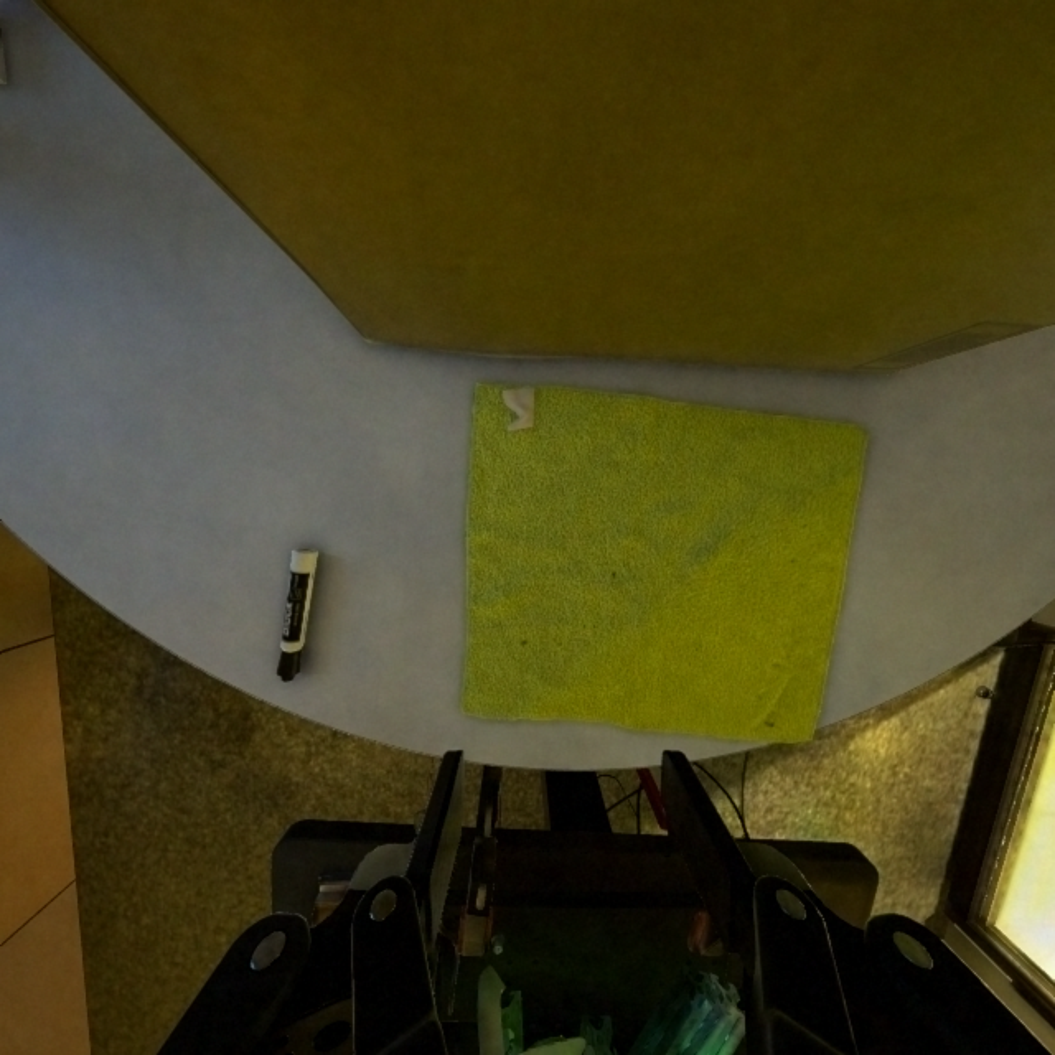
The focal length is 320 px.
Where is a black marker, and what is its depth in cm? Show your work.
Pixel: (309, 557)
Opposite edges: (292, 650), (305, 549)
Span in pixels = sqrt((305 - 292)^2 + (650 - 549)^2) = 102 px
Actual span: about 9.2 cm
Distance = focal length * actual span / span in pixels = 320 * 9.2 / 102 = 28.9 cm
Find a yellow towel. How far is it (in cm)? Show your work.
Pixel: (714, 529)
Opposite edges: (466, 547), (845, 579)
Span in pixels = sqrt((845 - 466)^2 + (579 - 547)^2) = 380 px
Actual span: about 36.3 cm
Distance = focal length * actual span / span in pixels = 320 * 36.3 / 380 = 30.6 cm
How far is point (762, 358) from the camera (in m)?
0.26
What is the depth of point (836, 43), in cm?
8.1
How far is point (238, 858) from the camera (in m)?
1.12
